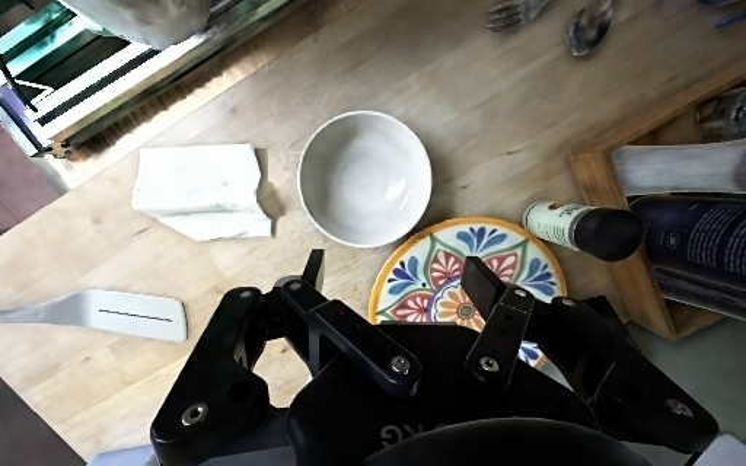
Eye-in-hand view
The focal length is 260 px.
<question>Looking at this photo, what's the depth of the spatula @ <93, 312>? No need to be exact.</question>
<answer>I'd estimate 14 inches.</answer>
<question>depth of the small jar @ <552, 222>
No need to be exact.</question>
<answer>I'd say 11 inches.</answer>
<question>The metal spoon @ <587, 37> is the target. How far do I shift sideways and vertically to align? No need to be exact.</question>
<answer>Move 10 inches to the right and 7 inches up to align with the metal spoon @ <587, 37>.</answer>
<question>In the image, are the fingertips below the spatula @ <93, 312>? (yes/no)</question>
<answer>No.</answer>
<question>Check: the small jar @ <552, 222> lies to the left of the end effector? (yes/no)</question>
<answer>No</answer>
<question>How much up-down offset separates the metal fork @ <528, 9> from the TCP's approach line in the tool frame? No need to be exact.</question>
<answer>About 8 inches up.</answer>
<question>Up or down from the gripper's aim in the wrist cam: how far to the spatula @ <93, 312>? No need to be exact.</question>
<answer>The spatula @ <93, 312> is 6 inches down.</answer>
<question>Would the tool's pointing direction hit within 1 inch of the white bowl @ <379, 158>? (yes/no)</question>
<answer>No</answer>
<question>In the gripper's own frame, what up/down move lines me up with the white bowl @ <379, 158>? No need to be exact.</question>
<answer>For the arm to point straight at the white bowl @ <379, 158>, its up/down shift in the end effector's frame is 2 inches up.</answer>
